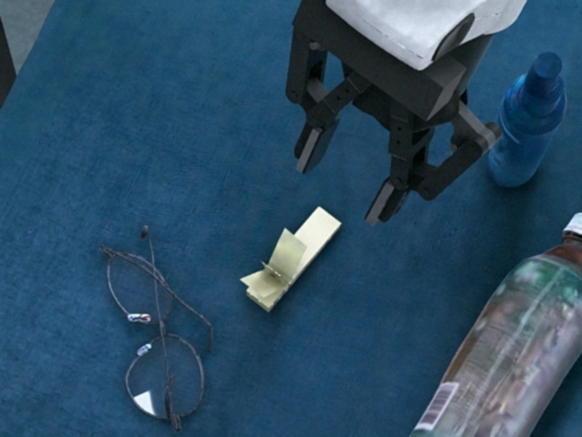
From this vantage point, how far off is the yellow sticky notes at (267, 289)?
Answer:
I'd say 1137 mm.
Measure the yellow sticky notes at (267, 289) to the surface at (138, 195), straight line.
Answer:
Looks like 123 mm.
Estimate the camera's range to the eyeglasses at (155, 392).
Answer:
1153 mm.
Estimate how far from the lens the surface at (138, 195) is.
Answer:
I'd say 1200 mm.
